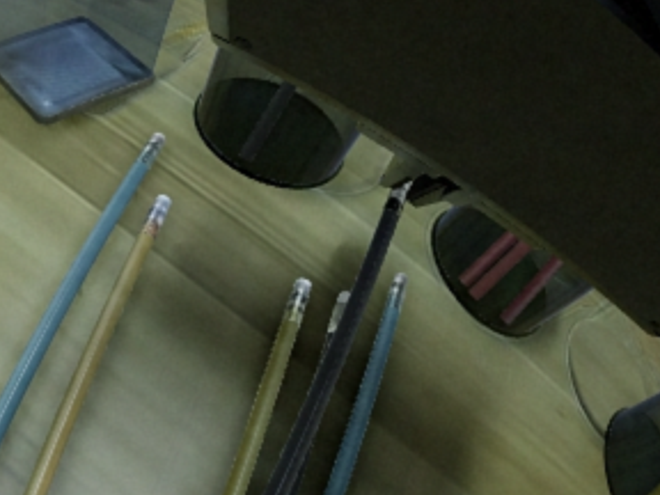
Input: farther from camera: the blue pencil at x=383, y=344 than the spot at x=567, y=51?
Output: yes
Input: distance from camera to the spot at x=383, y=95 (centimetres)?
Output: approx. 11 cm
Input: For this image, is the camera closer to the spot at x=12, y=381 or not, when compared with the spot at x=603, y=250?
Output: no
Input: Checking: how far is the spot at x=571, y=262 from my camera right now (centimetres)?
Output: approx. 14 cm
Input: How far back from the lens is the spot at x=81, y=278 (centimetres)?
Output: approx. 18 cm
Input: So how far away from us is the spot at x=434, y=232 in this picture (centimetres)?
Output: approx. 29 cm
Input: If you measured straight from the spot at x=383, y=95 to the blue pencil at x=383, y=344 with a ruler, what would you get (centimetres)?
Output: approx. 14 cm
